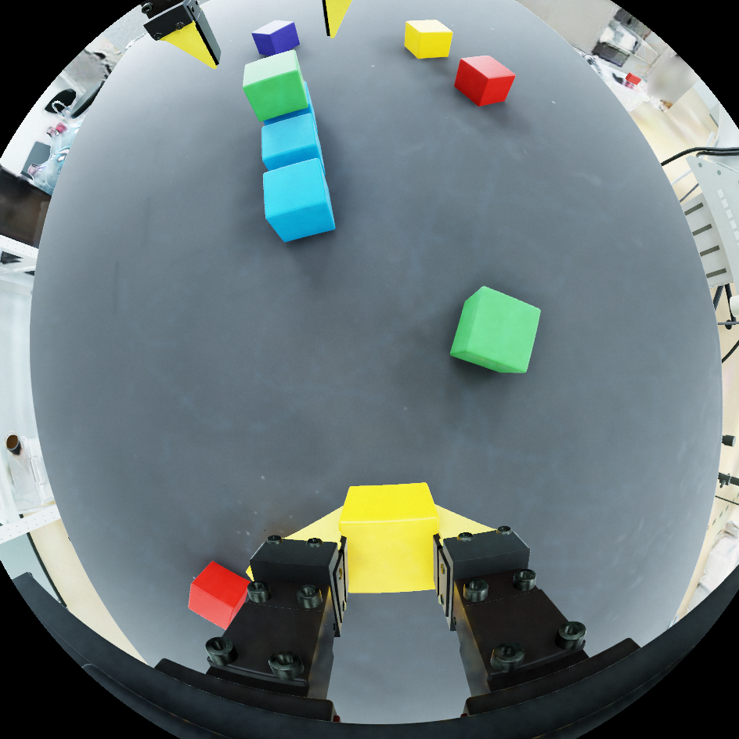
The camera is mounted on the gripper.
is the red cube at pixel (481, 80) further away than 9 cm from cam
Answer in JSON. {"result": true}
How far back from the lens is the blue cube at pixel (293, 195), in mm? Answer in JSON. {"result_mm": 119}
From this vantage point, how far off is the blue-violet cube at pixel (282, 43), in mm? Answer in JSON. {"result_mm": 139}
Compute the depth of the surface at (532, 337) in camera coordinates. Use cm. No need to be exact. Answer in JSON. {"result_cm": 11}
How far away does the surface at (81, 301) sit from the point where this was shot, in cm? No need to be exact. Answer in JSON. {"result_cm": 16}
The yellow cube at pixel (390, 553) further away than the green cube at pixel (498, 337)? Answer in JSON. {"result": false}
